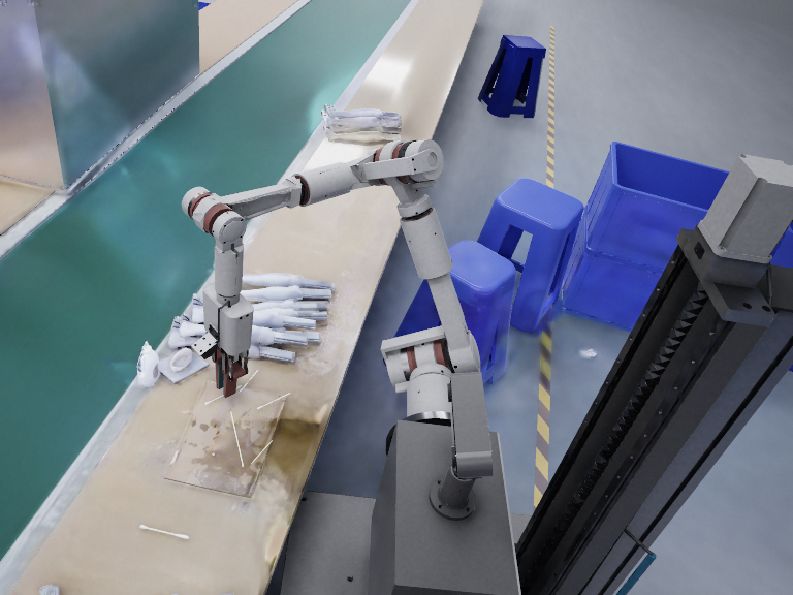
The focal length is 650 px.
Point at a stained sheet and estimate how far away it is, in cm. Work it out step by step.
Location: (218, 451)
Edge pixels: (188, 425), (267, 451)
Size in pixels = √((267 - 188)² + (451 - 425)²) = 83 px
True size ≈ 13.6 cm
Distance = focal length · true size / size in pixels = 650 · 13.6 / 83 = 106.5 cm
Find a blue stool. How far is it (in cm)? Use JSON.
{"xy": [509, 216], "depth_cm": 238.6}
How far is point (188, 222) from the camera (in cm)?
150.1
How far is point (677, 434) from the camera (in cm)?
72.9
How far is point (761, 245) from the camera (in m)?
0.619
